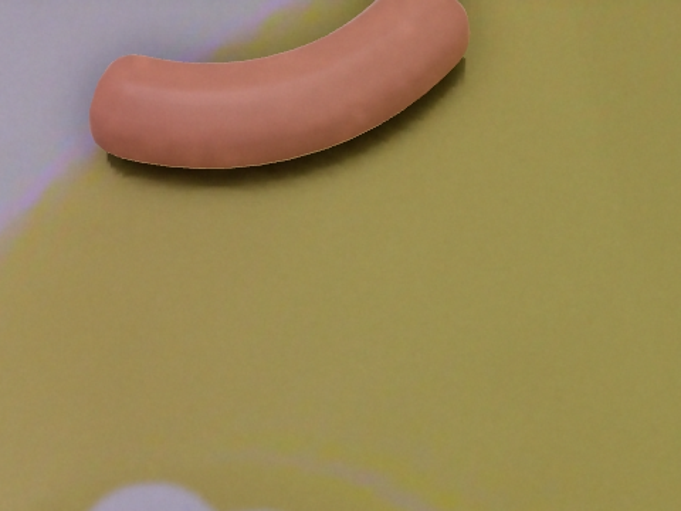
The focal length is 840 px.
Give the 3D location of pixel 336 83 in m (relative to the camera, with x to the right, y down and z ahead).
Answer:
(-0.001, -0.029, 0.143)

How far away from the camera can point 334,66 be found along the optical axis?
0.143 meters

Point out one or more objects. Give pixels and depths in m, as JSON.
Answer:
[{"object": "pink curved stick", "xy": [175, 121], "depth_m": 0.140}]

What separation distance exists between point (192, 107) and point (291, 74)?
18mm

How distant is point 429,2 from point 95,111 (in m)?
0.060

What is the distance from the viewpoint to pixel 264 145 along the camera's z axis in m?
0.144

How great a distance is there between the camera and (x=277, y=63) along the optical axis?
14.4 cm

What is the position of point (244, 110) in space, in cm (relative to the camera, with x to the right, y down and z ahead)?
(-1.6, -2.4, 14.1)

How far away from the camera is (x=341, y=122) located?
0.478 ft

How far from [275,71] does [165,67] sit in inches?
0.74

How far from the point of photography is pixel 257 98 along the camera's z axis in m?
0.141

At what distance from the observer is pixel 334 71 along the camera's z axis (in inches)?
5.63

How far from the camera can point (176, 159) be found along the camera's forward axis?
0.476 ft

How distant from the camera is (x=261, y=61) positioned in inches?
5.70

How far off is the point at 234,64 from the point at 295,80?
0.011 m
